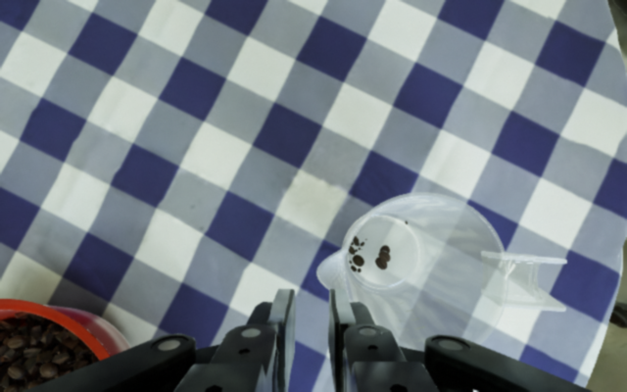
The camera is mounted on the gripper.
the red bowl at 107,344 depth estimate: 18 centimeters.
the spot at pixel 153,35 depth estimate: 24 centimeters.
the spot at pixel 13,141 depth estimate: 24 centimeters.
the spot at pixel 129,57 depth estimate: 24 centimeters.
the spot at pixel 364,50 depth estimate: 24 centimeters.
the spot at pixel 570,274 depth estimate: 22 centimeters.
